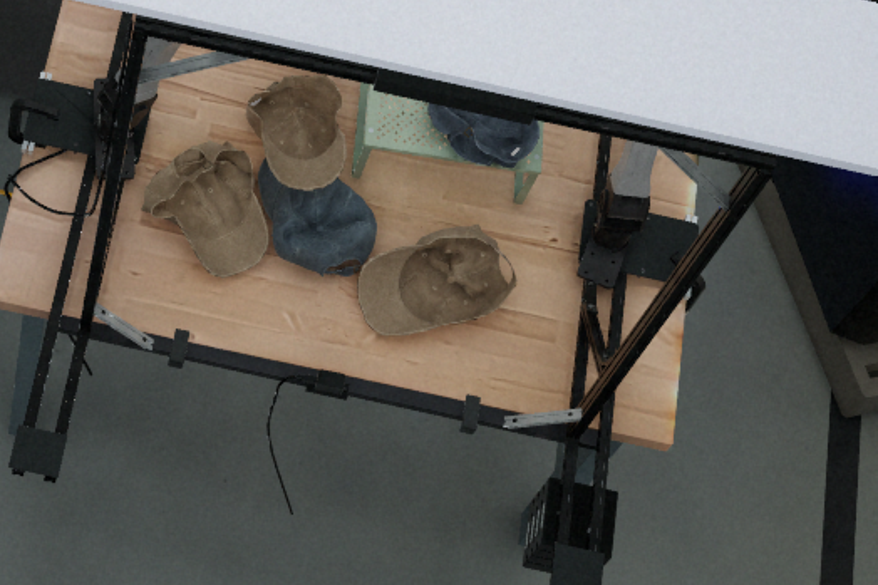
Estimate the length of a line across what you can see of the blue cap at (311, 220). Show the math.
True size ≈ 20.6 cm
Edge pixels: (264, 209), (375, 237)
Apparent size = √((375 - 264)² + (237 - 209)²) = 114 px
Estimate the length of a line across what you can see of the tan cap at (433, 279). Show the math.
True size ≈ 16.1 cm
Edge pixels: (420, 239), (449, 324)
Apparent size = √((449 - 420)² + (324 - 239)²) = 90 px
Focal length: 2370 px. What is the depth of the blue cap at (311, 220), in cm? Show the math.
Distance = focal length × true size / apparent size = 2370 × 20.6 / 114 = 428.3 cm
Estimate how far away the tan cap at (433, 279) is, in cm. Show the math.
Distance = focal length × true size / apparent size = 2370 × 16.1 / 90 = 424.0 cm
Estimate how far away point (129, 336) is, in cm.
408.2
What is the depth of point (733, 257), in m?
5.294
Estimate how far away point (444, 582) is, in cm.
484.6
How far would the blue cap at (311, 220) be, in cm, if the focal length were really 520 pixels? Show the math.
Distance = focal length × true size / apparent size = 520 × 20.6 / 114 = 94.0 cm
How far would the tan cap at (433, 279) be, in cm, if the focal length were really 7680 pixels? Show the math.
Distance = focal length × true size / apparent size = 7680 × 16.1 / 90 = 1373.9 cm
